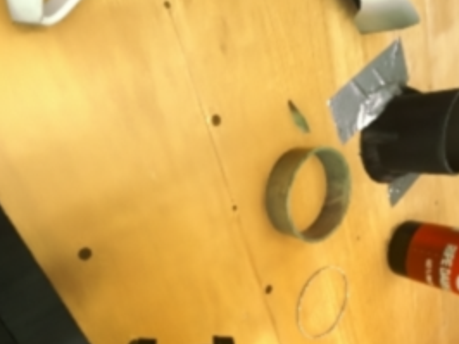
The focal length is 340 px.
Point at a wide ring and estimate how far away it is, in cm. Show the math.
Pixel: (326, 156)
Opposite edges: (308, 145), (308, 241)
Size in the image = 241 − 145 = 96 px
Actual size ≈ 8.3 cm
Distance = focal length × actual size ÷ size in the image = 340 × 8.3 ÷ 96 = 29.4 cm
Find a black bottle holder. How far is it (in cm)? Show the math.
Pixel: (411, 120)
Opposite edges: (420, 92), (420, 174)
Size in the image = 174 − 92 = 82 px
Actual size ≈ 7.7 cm
Distance = focal length × actual size ÷ size in the image = 340 × 7.7 ÷ 82 = 31.9 cm
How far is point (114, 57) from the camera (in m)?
0.205
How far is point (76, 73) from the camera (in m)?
0.196
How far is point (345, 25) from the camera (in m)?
0.304
